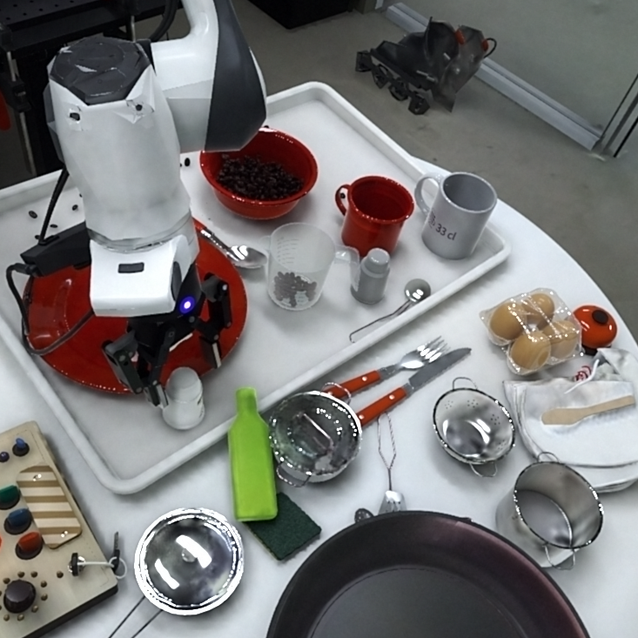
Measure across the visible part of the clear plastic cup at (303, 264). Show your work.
Real size ≈ 11.6 cm
Edges: (268, 272), (359, 254)
Size in the image = sqrt((359 - 268)^2 + (272 - 254)^2) = 93 px
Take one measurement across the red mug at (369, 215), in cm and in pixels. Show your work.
Real size ≈ 9.3 cm
Edges: (344, 218), (413, 211)
Size in the image = sqrt((413 - 344)^2 + (218 - 211)^2) = 69 px
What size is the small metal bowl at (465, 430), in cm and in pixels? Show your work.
Real size ≈ 9.8 cm
Edges: (438, 399), (507, 455)
Size in the image = sqrt((507 - 438)^2 + (455 - 399)^2) = 89 px
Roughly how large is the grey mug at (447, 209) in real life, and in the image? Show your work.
Real size ≈ 11.8 cm
Edges: (428, 249), (466, 173)
Size in the image = sqrt((466 - 428)^2 + (249 - 173)^2) = 85 px
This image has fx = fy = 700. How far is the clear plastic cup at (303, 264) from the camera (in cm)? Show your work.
Distance from the camera = focal length * real size / size in the image = 700 * 11.6 / 93 = 87.3 cm
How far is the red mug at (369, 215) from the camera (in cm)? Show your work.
Distance from the camera = focal length * real size / size in the image = 700 * 9.3 / 69 = 94.3 cm
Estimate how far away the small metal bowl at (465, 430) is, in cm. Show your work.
Distance from the camera = focal length * real size / size in the image = 700 * 9.8 / 89 = 77.1 cm
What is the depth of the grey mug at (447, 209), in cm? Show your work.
Distance from the camera = focal length * real size / size in the image = 700 * 11.8 / 85 = 97.2 cm
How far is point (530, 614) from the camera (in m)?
0.697
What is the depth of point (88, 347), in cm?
80.3
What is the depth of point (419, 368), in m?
0.879
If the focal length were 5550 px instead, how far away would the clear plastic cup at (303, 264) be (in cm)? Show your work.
Distance from the camera = focal length * real size / size in the image = 5550 * 11.6 / 93 = 692.3 cm
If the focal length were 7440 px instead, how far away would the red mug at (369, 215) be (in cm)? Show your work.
Distance from the camera = focal length * real size / size in the image = 7440 * 9.3 / 69 = 1002.8 cm
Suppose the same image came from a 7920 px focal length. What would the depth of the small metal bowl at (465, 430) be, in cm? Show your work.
Distance from the camera = focal length * real size / size in the image = 7920 * 9.8 / 89 = 872.1 cm
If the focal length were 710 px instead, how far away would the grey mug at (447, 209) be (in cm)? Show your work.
Distance from the camera = focal length * real size / size in the image = 710 * 11.8 / 85 = 98.6 cm
